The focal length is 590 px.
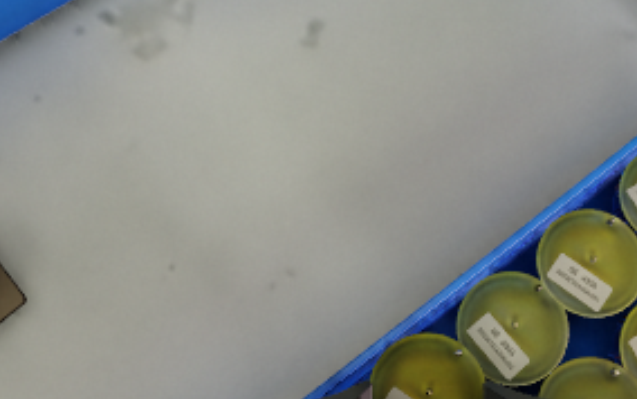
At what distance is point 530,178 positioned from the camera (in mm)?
222

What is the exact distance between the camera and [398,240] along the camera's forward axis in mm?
224

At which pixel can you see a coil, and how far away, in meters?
[440,395], 0.173 meters

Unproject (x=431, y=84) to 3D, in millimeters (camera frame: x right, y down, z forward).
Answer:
(49, -48, 238)

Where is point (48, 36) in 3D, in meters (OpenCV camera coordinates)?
(-0.110, -0.069, 0.271)

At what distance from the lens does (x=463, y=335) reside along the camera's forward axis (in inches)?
7.21

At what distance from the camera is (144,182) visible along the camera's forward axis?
247 millimetres

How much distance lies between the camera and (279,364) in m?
0.220

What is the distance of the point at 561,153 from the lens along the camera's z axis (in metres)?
0.222

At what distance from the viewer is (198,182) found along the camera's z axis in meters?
0.243

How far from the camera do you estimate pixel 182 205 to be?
24.2 centimetres
